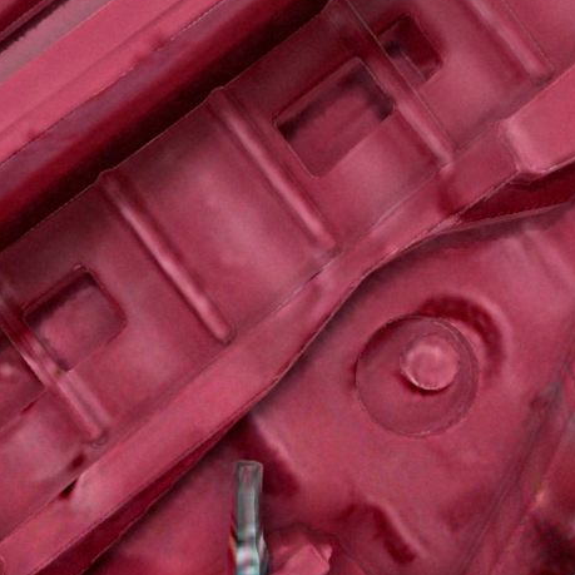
If I drew a straight line from pixel (194, 123) to pixel (199, 60), how long would it be in m?
0.011 m.
I'd like the distance from the camera to pixel (544, 487). In m, please.
0.083 m.
Pixel (368, 426) to pixel (445, 139), how far in m?
0.038 m.
Between pixel (436, 550) and pixel (279, 119), how far is it in m?
0.062 m.
